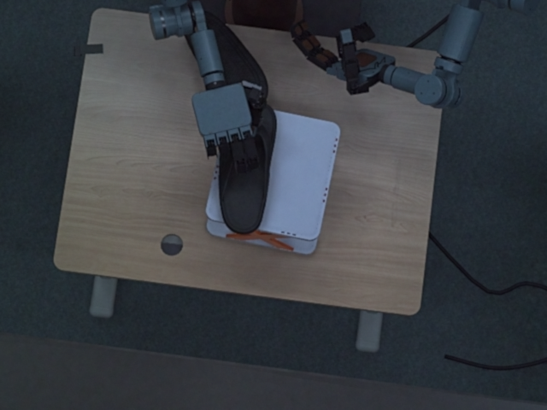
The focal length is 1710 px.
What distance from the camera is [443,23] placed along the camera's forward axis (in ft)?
14.62

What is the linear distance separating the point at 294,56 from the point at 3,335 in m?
2.17

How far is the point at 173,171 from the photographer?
3753mm

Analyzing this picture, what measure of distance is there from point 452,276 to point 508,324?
18.5 cm

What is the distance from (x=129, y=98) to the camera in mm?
3786

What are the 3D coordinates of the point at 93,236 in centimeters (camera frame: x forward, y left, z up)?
(371.8, 39.2, -6.8)

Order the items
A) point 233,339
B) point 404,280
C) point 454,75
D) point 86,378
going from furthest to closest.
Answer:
point 233,339, point 404,280, point 454,75, point 86,378

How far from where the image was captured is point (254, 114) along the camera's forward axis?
3510 millimetres

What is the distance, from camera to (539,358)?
4.29 metres

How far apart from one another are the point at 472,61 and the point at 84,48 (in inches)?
44.82

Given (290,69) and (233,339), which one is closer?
(290,69)

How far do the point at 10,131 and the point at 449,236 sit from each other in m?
1.15

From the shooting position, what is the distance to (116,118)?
3775 mm

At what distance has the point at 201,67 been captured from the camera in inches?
136.30

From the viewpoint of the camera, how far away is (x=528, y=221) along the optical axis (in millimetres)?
4360

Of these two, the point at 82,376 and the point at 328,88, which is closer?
the point at 82,376

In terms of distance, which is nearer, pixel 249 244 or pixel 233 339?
pixel 249 244

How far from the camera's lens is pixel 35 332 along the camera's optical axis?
4266mm

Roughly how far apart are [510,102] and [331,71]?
38.21 inches

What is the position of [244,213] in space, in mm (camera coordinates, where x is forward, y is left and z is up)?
(3538, 61, -17)

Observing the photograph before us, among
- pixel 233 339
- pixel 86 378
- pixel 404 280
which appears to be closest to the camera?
pixel 86 378

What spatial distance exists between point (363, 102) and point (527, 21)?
0.86 metres

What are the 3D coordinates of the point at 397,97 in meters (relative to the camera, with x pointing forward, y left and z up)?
(3.803, -0.275, 0.239)
